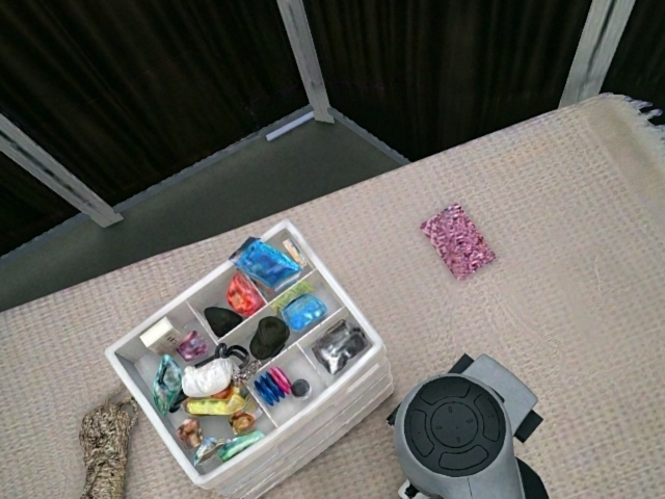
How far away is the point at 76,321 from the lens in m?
0.99

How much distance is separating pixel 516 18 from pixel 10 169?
0.89 metres

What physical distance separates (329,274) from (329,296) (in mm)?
43

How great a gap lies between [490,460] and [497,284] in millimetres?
453

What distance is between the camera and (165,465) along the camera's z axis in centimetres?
91.9

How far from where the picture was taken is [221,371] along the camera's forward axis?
0.70 meters

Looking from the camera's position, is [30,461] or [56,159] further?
[56,159]

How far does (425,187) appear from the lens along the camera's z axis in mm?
1004

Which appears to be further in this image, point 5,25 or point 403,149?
point 403,149

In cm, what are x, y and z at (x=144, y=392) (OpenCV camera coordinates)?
(-17.3, 13.2, 72.5)

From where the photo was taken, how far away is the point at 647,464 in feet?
2.84

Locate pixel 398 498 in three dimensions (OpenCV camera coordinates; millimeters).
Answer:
(74, 279, 880)

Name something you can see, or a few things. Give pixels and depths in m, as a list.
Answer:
- pink patterned rectangle (444,234): 0.976 m
- white small box (159,343): 0.720 m
- wrapped brown sweet (193,432): 0.710 m
- crumpled shiny wrapper (204,451): 0.699 m
- blue plastic packet (275,267): 0.732 m
- shiny dark packet (344,337): 0.743 m

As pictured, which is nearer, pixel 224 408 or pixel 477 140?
pixel 224 408

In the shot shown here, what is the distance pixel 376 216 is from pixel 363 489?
1.089 feet

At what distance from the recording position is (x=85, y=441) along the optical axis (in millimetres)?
909

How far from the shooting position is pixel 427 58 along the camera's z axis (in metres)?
1.25

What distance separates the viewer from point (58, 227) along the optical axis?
1.70 meters
